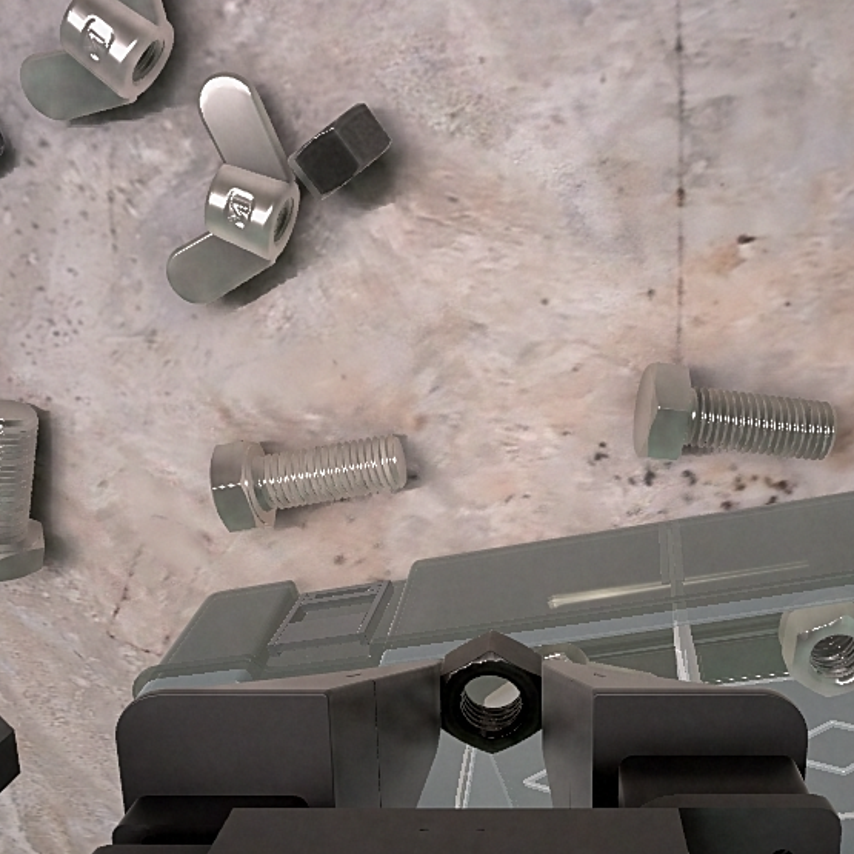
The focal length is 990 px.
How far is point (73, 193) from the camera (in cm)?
24.7
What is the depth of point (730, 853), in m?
0.116
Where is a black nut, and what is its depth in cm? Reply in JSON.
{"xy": [520, 671], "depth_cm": 19.6}
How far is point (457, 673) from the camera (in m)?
0.196
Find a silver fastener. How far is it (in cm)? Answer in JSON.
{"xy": [230, 248], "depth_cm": 23.9}
